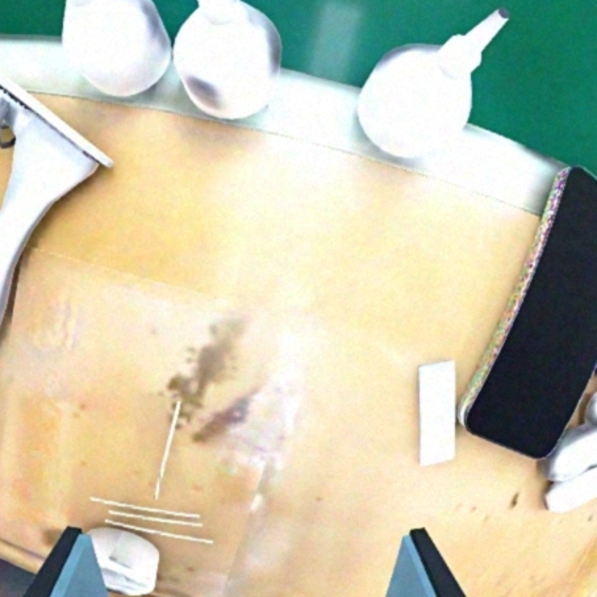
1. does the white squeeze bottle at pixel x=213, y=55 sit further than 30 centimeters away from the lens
No
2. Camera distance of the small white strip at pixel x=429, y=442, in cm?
21.9 centimeters
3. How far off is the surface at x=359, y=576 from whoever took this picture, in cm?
23.3 centimeters
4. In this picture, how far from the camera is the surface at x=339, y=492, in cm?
22.4 centimeters
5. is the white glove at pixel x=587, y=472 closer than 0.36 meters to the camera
Yes
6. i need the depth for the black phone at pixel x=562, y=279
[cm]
20.7 centimeters
